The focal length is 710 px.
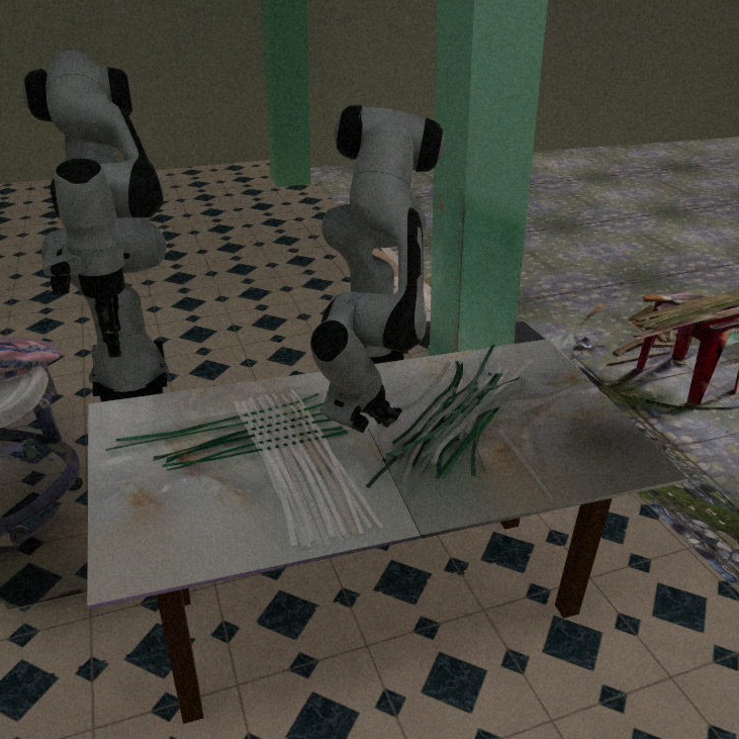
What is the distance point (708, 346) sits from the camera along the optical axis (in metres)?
2.70

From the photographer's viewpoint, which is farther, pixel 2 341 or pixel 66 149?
pixel 2 341

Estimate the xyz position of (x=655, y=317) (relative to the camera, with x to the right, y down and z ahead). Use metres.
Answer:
(1.099, -0.198, 2.732)

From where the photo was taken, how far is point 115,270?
123.7 cm

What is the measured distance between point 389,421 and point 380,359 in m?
0.46

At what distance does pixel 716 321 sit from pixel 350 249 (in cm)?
172.5

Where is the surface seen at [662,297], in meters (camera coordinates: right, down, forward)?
(1.183, -0.289, 2.871)

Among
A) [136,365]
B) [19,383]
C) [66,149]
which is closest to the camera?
[66,149]

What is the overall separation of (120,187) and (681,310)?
7.432ft

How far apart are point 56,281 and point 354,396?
54.6cm

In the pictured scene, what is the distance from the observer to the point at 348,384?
1268mm

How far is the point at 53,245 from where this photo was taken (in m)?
1.51

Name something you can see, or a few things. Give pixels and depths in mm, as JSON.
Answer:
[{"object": "round seat", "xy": [20, 392], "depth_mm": 2017}, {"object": "bamboo slat", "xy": [673, 321], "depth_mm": 2696}, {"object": "red stool", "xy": [700, 332], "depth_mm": 2729}]

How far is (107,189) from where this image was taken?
46.37 inches

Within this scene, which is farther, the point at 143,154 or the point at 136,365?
the point at 136,365

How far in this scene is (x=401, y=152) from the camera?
1299 millimetres

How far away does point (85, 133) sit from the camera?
1362 millimetres

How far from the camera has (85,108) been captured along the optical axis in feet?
4.37
